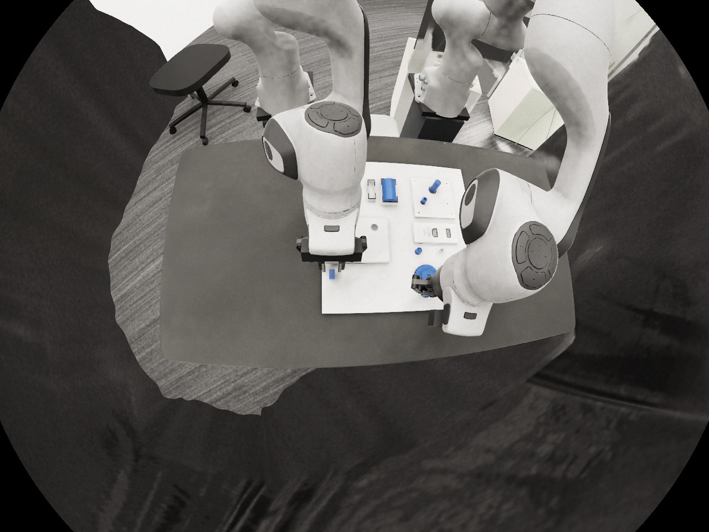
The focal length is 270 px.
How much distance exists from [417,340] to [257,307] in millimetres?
373

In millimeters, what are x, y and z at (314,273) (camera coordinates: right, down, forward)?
(-91, 17, 598)

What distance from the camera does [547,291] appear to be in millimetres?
640

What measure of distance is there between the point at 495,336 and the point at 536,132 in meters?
1.758

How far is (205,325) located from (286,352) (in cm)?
20.7

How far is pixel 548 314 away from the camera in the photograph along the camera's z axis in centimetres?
62.6

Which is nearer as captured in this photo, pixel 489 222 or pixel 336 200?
pixel 489 222

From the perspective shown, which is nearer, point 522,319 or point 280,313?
point 280,313

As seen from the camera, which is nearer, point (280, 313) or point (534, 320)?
point (280, 313)

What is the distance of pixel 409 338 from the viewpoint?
0.584 meters

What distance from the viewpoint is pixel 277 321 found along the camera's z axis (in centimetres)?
56.9

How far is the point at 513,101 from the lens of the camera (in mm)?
1355

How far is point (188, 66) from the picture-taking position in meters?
1.048

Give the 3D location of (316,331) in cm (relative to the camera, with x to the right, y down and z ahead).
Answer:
(-8.4, 14.3, 57.2)

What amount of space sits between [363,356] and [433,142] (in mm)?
616

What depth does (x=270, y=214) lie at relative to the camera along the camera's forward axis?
0.618 m

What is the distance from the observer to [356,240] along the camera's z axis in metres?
0.398
